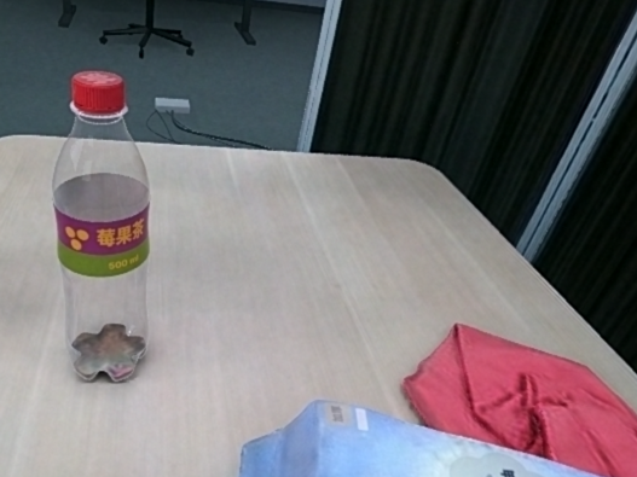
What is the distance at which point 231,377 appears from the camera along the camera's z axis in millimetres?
423

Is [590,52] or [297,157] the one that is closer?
[297,157]

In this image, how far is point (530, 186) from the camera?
40.15 inches

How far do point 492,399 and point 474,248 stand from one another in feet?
0.90

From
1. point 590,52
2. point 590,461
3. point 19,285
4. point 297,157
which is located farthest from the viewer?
point 590,52

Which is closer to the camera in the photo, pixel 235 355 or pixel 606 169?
pixel 235 355

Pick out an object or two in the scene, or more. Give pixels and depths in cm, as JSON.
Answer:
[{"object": "clear drink bottle", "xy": [96, 249], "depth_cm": 31.3}]

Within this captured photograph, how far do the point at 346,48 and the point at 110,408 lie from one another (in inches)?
25.63

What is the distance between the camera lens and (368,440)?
30.7 centimetres

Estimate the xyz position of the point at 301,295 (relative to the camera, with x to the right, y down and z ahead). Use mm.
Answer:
(-22, 58, 532)

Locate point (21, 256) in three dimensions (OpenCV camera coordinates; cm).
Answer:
(-30.2, 1.8, 48.7)

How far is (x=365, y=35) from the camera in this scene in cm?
81.0

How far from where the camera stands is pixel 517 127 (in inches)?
36.94

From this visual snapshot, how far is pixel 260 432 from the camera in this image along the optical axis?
1.269ft

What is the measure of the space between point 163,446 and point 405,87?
27.01 inches

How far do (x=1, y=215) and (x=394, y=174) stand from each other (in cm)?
56.2

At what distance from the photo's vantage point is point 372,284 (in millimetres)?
574

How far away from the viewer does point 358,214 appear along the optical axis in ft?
2.30
